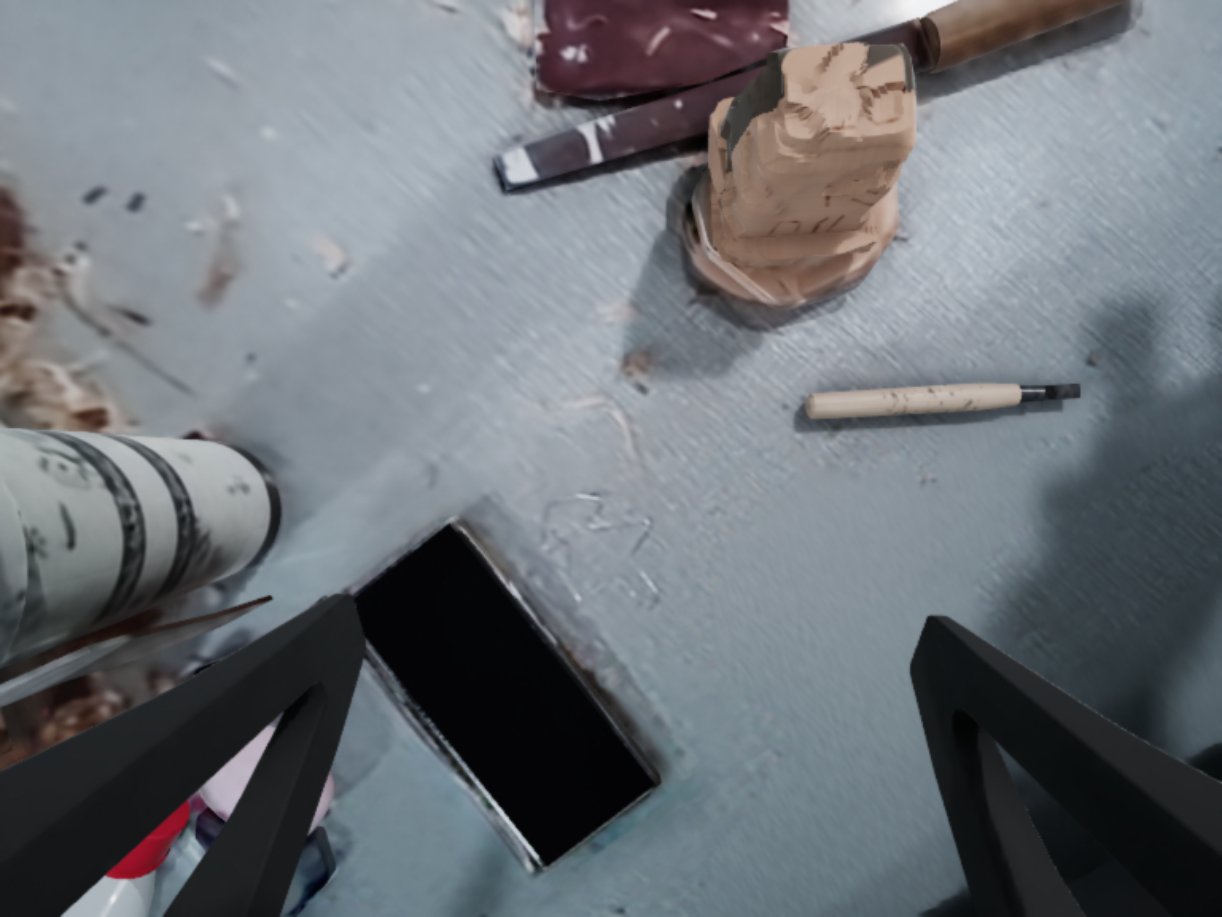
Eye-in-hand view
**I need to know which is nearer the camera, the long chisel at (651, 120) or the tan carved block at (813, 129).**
the tan carved block

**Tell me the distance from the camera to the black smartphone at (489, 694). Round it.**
about 12 inches

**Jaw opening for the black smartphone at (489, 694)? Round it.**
about 3 inches

